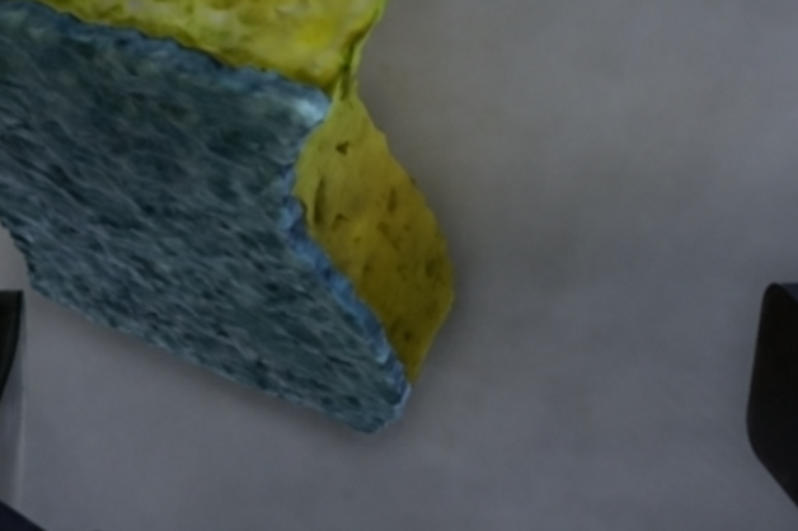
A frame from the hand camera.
Where does point (779, 186) sit relative to the end effector, in its frame, along all three axes?
Looks like 6.9 cm to the right, 0.2 cm up and 3.8 cm forward.
What is the current distance between the fingertips and point (685, 266)?
Something like 7.1 cm.
How far from the tips of my gripper is point (191, 267)?
About 3.0 cm from point (191, 267).
